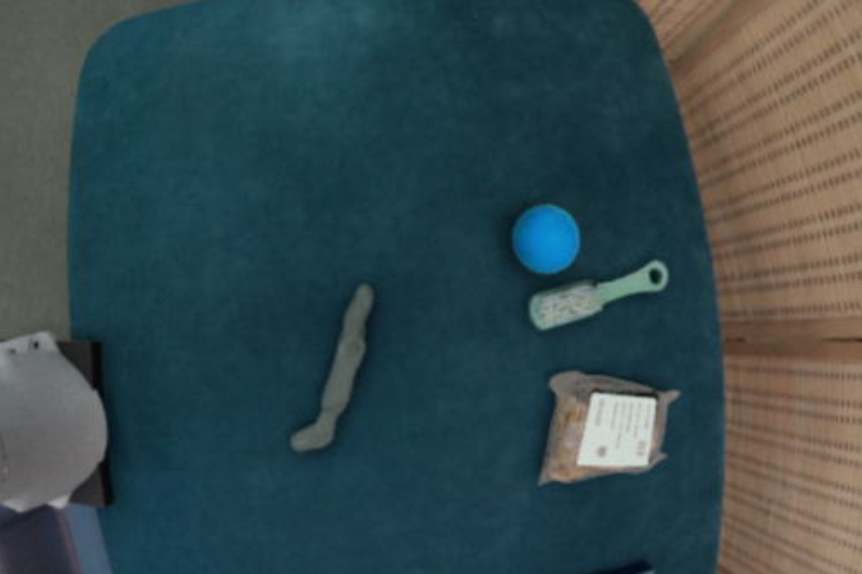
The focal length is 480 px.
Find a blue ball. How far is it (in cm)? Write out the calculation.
Pixel: (546, 236)
Edges: (546, 204), (546, 273)
Span in the image = 273 − 204 = 69 px
Physical span ≈ 6.0 cm
Depth = focal length × physical span ÷ span in the image = 480 × 6.0 ÷ 69 = 41.7 cm
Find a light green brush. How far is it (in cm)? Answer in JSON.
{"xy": [563, 298], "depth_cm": 42.5}
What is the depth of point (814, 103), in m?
0.377
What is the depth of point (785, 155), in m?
0.455
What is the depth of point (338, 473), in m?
0.428
